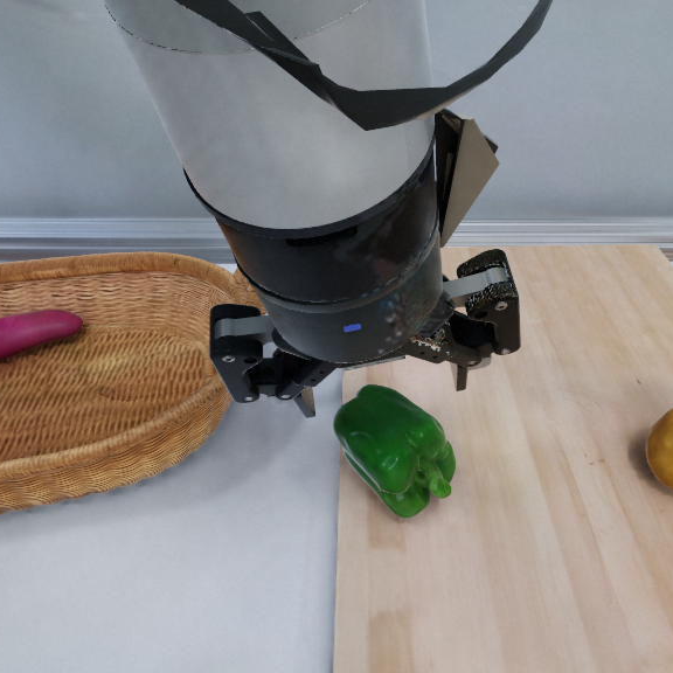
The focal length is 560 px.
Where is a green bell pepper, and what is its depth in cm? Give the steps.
Pixel: (372, 439)
Opposite edges: (354, 398), (443, 498)
Size in the image = sqrt((443 - 354)^2 + (498 - 398)^2) = 134 px
Real size: about 8.5 cm
Distance from the camera = focal length * real size / size in the image = 560 * 8.5 / 134 = 35.5 cm
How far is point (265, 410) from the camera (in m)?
0.473
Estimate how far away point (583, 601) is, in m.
0.323
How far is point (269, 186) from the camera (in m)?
0.136
